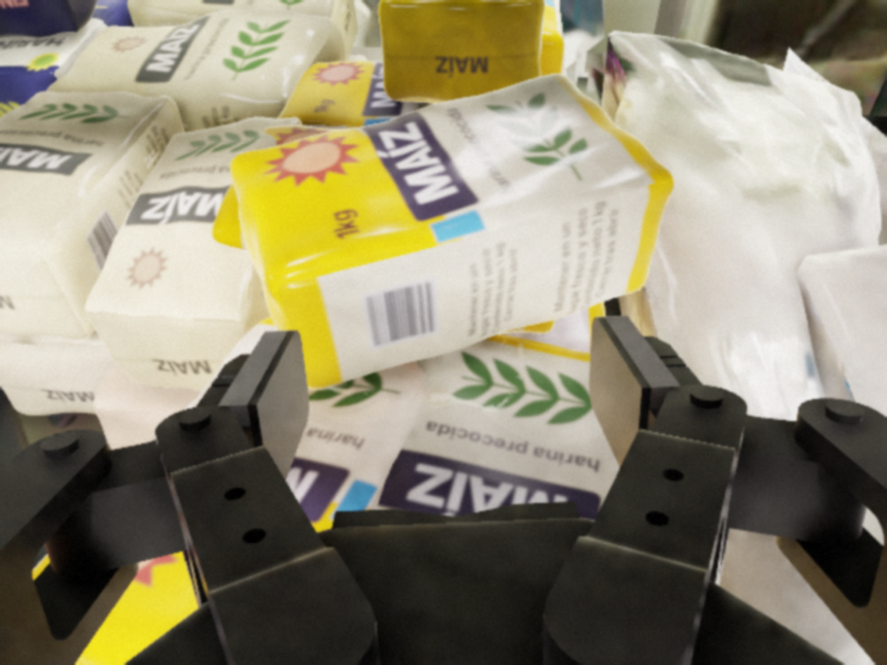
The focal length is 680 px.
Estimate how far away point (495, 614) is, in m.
0.070
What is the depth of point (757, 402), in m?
0.330
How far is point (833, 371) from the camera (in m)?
0.344
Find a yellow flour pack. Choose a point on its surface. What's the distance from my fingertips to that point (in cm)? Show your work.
Where the fingertips would meet: pixel (448, 364), depth ~ 15.3 cm
Yellow flour pack: pixel (535, 186), depth ~ 26.5 cm
Ahead = object depth - fingertip depth = 26.5 - 15.3 = 11.2 cm
Right of the fingertips ~ 3.5 cm
Down from the fingertips ~ -6.4 cm
Distance = sqrt(ahead**2 + right**2 + down**2) = sqrt(11.2**2 + 3.5**2 + (-6.4)**2) = 13.4 cm
